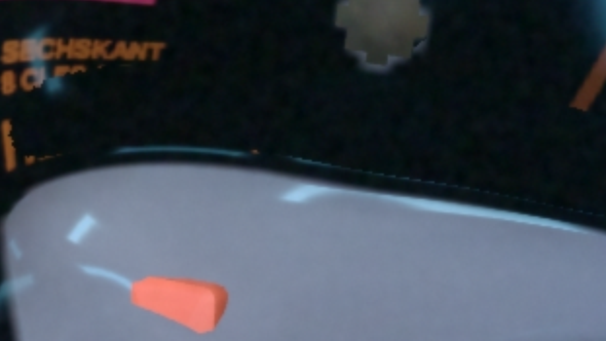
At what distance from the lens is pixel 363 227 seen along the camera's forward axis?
0.11 m

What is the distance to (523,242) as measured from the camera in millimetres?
107

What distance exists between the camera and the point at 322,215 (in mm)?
109

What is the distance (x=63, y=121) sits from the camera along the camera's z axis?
0.10 metres

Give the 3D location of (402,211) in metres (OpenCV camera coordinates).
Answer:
(0.009, 0.004, 0.109)

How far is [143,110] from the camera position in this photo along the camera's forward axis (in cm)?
10.5

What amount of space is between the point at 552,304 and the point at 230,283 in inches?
1.07

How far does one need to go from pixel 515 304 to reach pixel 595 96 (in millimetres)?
19

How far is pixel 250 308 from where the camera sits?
0.10 m

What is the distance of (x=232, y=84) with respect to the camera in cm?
10.5

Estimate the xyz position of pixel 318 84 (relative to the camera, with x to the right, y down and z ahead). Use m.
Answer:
(0.001, -0.008, 0.105)

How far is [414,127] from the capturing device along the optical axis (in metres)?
0.11

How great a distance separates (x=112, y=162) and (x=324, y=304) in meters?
0.02

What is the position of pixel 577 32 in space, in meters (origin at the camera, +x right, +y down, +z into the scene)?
(0.022, -0.011, 0.098)

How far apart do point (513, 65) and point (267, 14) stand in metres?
0.02

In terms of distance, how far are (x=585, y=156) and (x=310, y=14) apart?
0.03 m

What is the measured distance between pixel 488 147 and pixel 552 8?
1.4 cm

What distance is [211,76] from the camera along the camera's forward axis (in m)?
0.10
